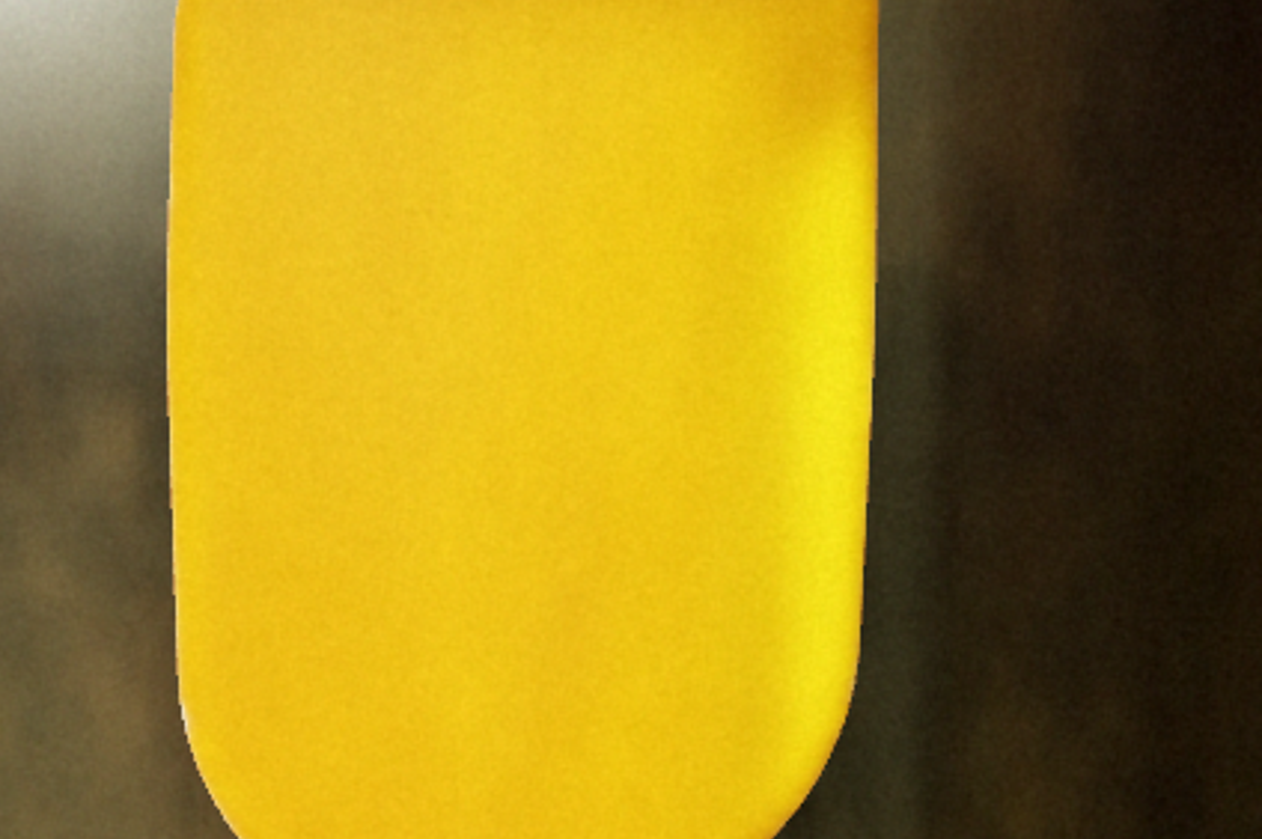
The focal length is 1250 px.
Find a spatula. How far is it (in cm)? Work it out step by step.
Position in the image: (453, 224)
Endpoints: (178, 661), (856, 661)
Apparent span = 856 − 178 = 678 px
True span ≈ 5.2 cm
Distance from the camera = focal length × true span / apparent span = 1250 × 5.2 / 678 = 9.6 cm
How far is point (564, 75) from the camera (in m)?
0.089
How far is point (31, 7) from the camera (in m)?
0.146
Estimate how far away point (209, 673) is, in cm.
9.7
